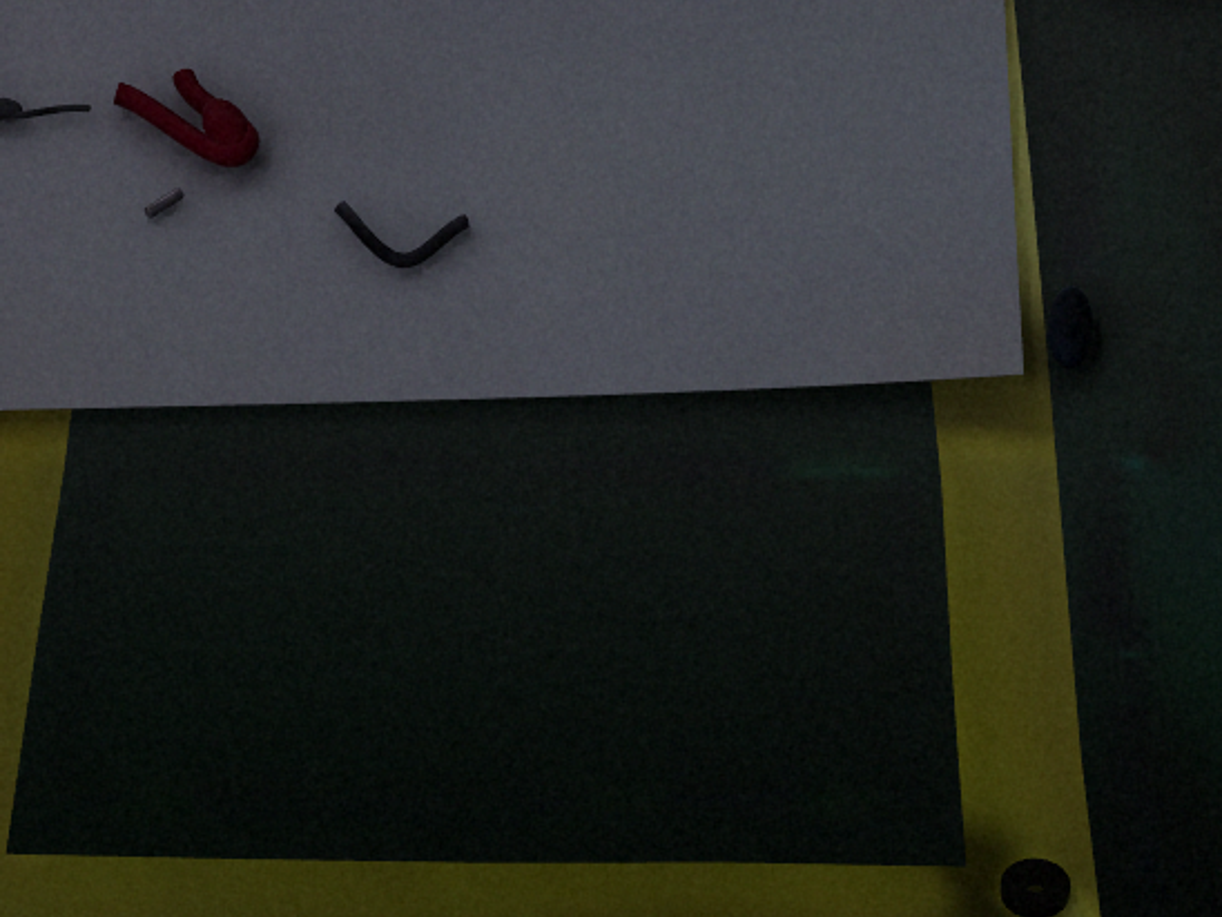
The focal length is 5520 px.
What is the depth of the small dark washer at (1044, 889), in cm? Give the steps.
Physical size ≈ 1.1 cm
Opposite edges: (999, 889), (1069, 889)
Size in the image = 1069 - 999 = 70 px
Depth = focal length * physical size / size in the image = 5520 * 1.1 / 70 = 86.7 cm
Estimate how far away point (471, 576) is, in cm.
90.2
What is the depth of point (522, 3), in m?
1.01
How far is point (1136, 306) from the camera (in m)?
0.95
